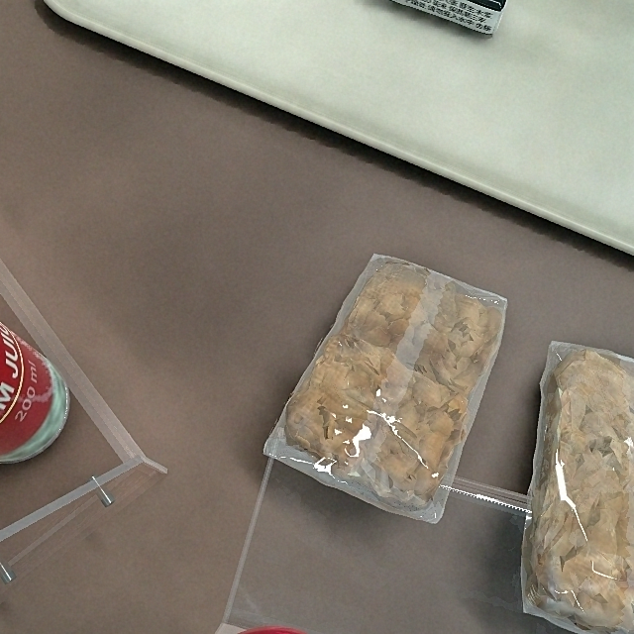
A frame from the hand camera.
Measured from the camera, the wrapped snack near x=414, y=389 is 0.276 m away.
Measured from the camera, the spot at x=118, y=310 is 0.336 m away.
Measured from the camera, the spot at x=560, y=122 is 0.370 m away.
